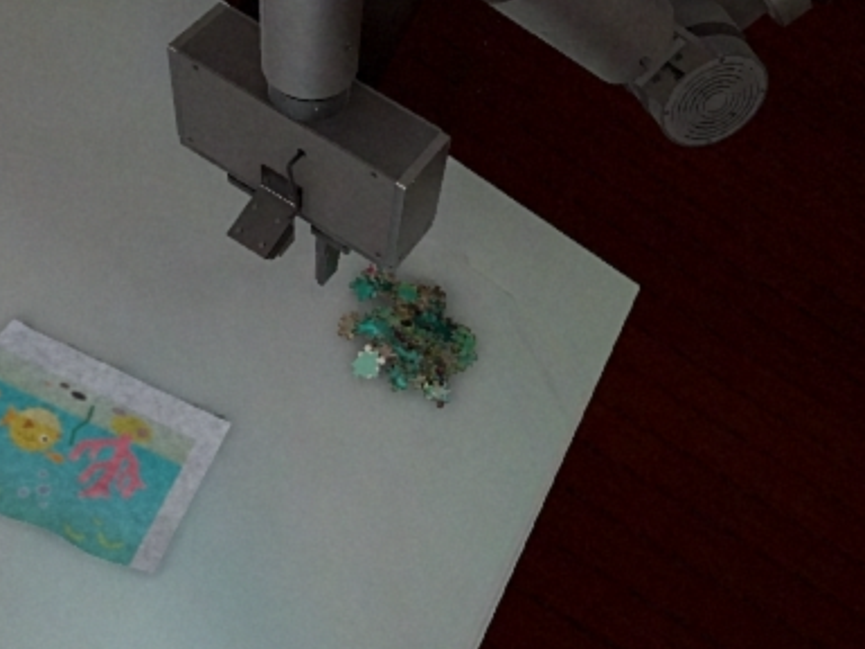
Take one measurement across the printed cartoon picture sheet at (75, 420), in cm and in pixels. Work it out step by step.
Real span ≈ 10.2 cm
Edge pixels: (27, 522), (103, 363)
Apparent span = sqrt((103 - 27)^2 + (522 - 363)^2) = 176 px
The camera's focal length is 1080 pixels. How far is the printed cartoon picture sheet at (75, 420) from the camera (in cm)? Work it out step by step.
Distance from the camera = focal length * real span / apparent span = 1080 * 10.2 / 176 = 62.6 cm
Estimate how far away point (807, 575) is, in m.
1.746
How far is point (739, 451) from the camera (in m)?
1.832
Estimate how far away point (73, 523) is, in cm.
59.3
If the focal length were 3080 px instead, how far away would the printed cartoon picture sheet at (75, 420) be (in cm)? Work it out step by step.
Distance from the camera = focal length * real span / apparent span = 3080 * 10.2 / 176 = 178.5 cm
